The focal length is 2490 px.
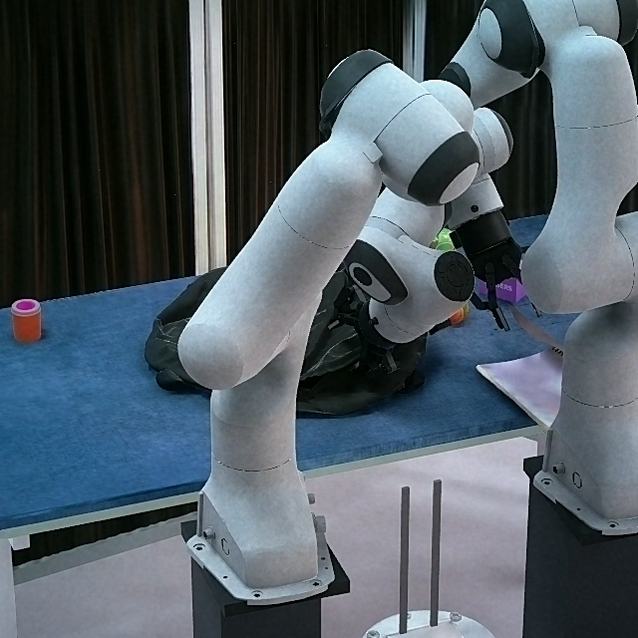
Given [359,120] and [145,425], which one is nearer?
[359,120]

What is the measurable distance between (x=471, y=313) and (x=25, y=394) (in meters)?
0.717

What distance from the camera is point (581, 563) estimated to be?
3.440 metres

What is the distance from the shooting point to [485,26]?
325.2cm

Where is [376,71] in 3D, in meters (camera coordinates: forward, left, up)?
(3.006, -0.069, 0.300)

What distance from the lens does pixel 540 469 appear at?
136.42 inches

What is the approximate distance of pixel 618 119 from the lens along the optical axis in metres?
3.204

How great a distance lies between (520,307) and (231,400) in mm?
854

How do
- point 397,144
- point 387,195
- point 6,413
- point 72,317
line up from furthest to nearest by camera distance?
point 72,317 → point 6,413 → point 387,195 → point 397,144

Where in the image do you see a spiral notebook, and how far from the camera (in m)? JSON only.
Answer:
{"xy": [536, 379], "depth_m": 3.694}

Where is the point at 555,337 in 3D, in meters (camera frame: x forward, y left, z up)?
(3.831, -0.365, -0.028)

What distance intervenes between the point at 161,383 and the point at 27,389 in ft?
0.662

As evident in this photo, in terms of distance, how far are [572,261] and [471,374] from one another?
1.777 ft

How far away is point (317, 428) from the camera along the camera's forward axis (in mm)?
3596

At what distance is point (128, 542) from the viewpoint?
170.09 inches

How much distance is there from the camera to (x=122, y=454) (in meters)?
3.534

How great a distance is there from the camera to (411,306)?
3382mm
